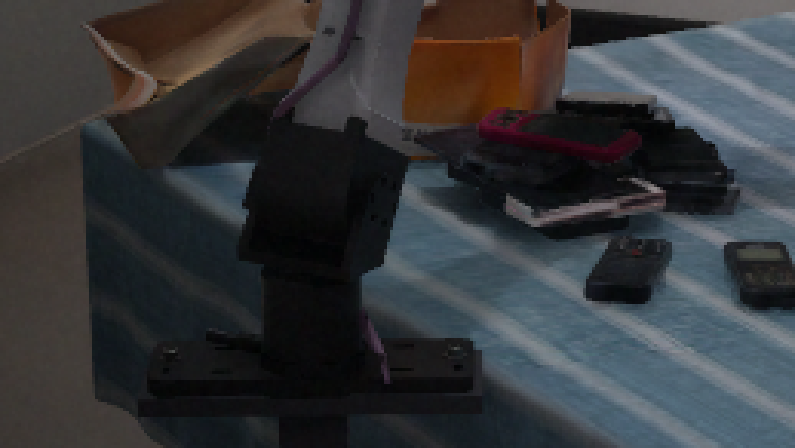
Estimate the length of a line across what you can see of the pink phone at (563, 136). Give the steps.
Real span ≈ 11.8 cm
Endpoints: (479, 120), (637, 150)
Span in the image = √((637 − 479)² + (150 − 120)²) = 161 px
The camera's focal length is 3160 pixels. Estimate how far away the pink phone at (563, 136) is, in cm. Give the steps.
Depth = focal length × real span / span in the image = 3160 × 11.8 / 161 = 231.6 cm
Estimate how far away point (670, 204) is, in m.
2.296
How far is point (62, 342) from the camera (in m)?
3.359
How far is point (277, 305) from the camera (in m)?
1.931
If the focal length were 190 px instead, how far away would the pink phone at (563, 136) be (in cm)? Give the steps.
Depth = focal length × real span / span in the image = 190 × 11.8 / 161 = 13.9 cm
